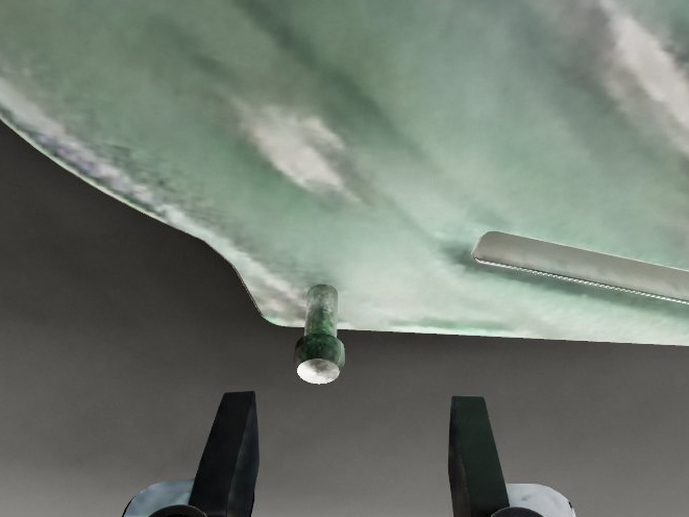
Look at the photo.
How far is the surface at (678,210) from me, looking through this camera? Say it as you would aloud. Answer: One hundred fifty-four millimetres.
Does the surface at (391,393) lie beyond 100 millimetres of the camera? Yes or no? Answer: Yes.
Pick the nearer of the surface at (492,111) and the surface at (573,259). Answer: The surface at (492,111).
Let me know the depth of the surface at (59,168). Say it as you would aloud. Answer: One hundred seventy-seven millimetres.
